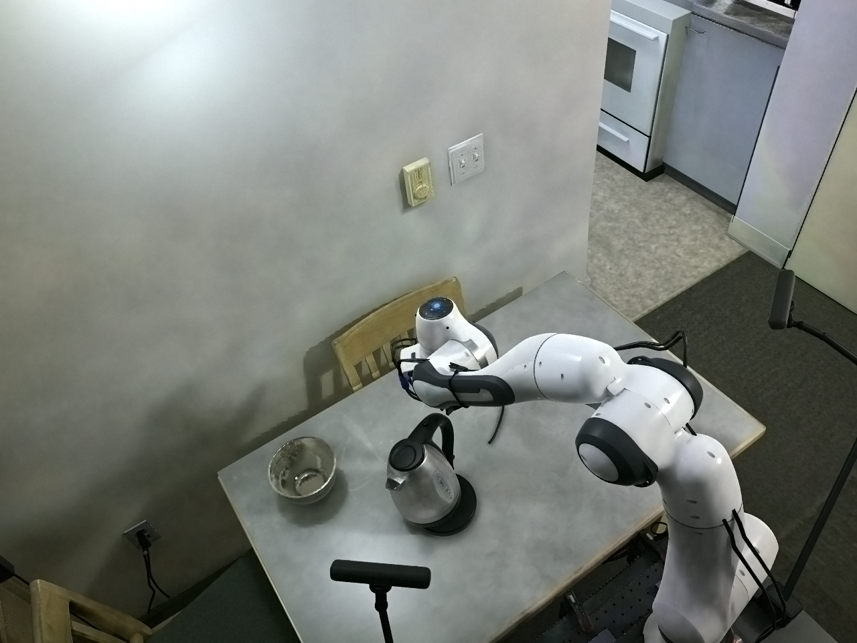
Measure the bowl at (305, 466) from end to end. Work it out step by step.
Actual span ~ 16.9 cm
Edges: (301, 436), (301, 504)
Apparent span = 504 - 436 = 68 px
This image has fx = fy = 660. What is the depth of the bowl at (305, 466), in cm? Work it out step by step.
Distance from the camera = focal length * actual span / apparent span = 660 * 16.9 / 68 = 164.0 cm
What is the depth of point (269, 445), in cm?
177.0
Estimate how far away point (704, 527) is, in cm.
93.5
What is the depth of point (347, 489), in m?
1.660
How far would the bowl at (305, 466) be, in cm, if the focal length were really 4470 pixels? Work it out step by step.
Distance from the camera = focal length * actual span / apparent span = 4470 * 16.9 / 68 = 1110.9 cm
